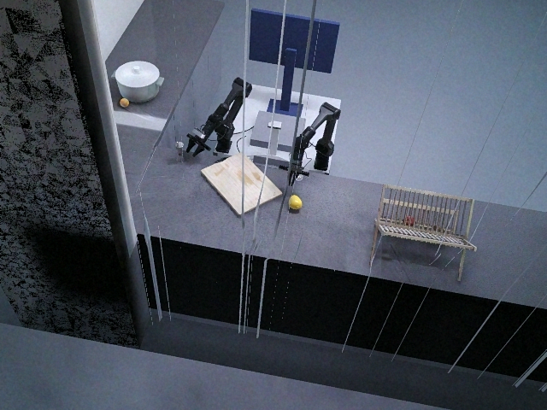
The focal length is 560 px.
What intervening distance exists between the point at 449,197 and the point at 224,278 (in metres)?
1.201

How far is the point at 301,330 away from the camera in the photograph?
320.8cm

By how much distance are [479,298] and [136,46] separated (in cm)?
267.4

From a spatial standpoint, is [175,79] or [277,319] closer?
[277,319]

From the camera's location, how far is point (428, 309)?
283.6 cm

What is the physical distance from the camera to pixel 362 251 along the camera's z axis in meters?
2.785

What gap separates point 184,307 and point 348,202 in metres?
1.118

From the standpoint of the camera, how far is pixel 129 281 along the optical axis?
278.0 cm

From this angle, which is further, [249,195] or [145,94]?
[145,94]

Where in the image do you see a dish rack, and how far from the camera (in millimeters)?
[424, 232], 2692 millimeters

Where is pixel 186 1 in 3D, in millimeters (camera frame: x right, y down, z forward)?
(-650, -1527, 4210)

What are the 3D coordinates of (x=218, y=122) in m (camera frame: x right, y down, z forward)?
(-0.300, -0.449, 3.060)

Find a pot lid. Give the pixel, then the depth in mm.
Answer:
(130,73), 3337 mm

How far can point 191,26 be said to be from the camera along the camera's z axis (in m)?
3.989

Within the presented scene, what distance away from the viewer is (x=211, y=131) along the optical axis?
306.0cm

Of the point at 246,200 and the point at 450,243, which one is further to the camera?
the point at 246,200

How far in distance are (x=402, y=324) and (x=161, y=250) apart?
132.0 centimetres

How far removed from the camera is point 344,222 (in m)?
2.900

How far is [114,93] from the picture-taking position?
135.58 inches
